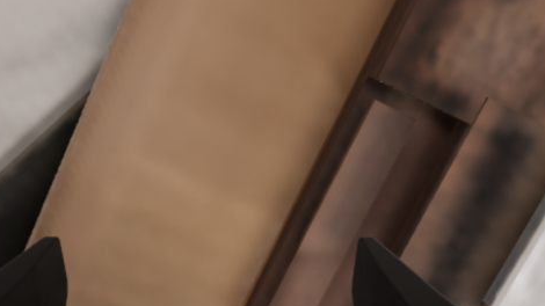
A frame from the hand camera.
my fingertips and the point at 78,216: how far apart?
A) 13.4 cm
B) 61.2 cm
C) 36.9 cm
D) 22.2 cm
A
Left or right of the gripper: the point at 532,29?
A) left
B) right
B
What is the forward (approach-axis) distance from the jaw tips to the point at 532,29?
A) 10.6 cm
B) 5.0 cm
A
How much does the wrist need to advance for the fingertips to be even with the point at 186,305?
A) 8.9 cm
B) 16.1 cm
A
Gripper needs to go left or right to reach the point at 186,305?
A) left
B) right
A
